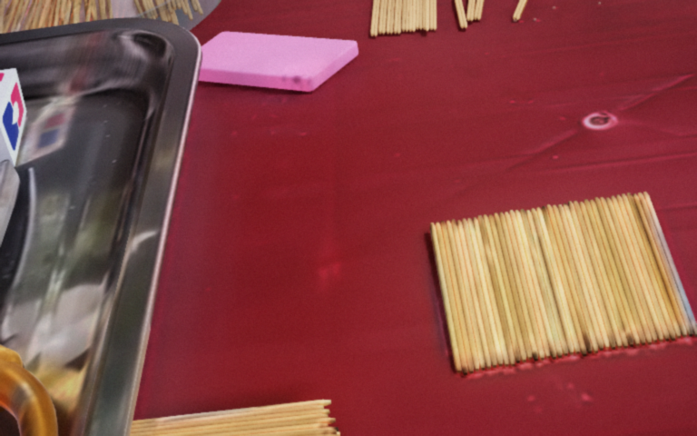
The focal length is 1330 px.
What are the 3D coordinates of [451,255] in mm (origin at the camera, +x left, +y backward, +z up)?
(-30, -384, -11)

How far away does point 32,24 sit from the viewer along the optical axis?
552 mm

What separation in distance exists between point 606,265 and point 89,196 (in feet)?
0.57

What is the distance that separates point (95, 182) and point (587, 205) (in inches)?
6.48

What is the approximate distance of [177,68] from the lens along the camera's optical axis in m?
0.46

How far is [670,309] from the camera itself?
0.35 meters

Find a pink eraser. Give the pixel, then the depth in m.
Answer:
(300, 63), 0.490 m

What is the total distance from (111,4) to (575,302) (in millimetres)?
284

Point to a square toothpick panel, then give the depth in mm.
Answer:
[595,292], 362 mm

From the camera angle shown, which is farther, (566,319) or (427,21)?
(427,21)

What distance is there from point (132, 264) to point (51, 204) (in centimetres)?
8.3

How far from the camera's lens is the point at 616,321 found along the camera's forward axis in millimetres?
351

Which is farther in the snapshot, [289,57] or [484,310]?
[289,57]

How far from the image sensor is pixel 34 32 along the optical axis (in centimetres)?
50.5

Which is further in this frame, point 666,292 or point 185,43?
point 185,43

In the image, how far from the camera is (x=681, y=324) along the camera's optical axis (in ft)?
1.14

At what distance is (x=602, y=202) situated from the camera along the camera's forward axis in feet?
1.30

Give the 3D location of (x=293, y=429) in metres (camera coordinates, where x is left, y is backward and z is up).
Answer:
(0.014, -0.333, -0.053)

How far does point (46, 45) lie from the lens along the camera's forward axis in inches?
19.65
